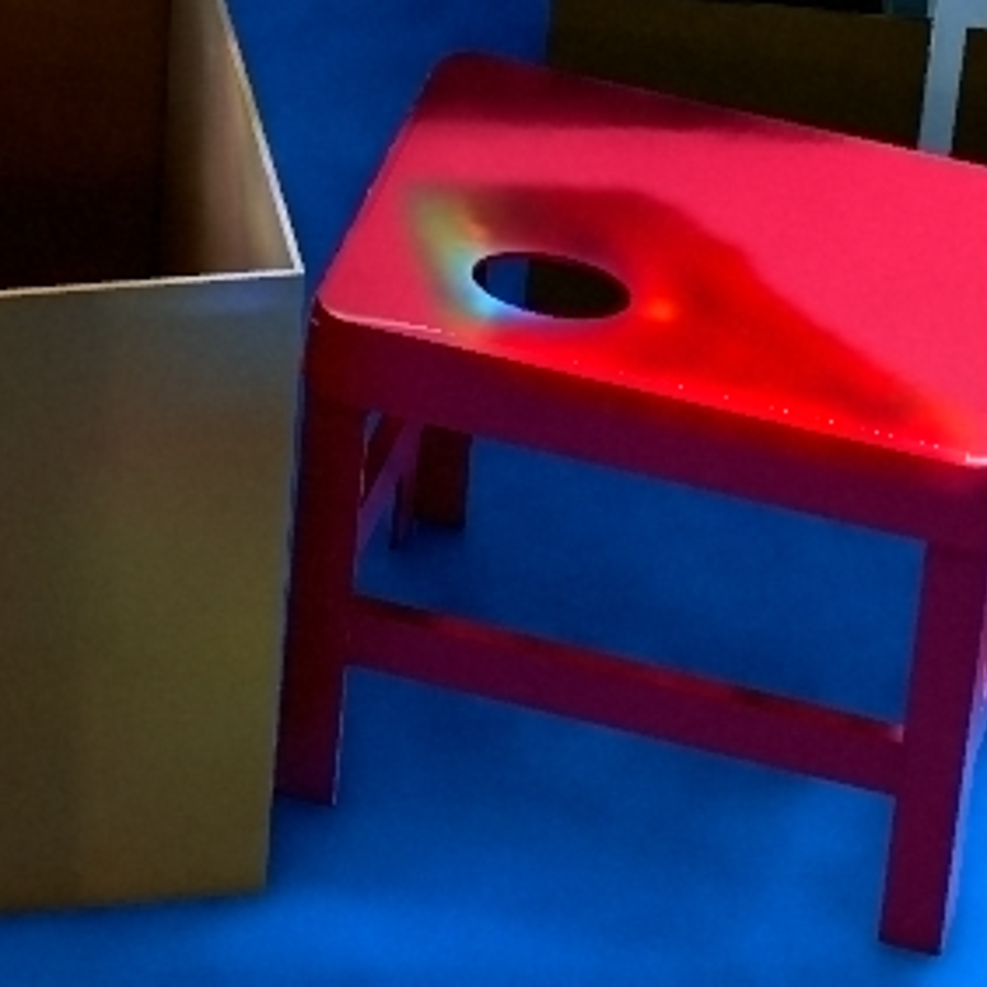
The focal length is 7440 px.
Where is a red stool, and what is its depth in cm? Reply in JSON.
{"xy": [887, 397], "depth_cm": 443.9}
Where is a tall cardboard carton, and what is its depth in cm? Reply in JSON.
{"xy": [131, 229], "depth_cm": 482.5}
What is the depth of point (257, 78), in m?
5.31
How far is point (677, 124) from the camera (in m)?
4.64
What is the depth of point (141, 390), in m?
4.37
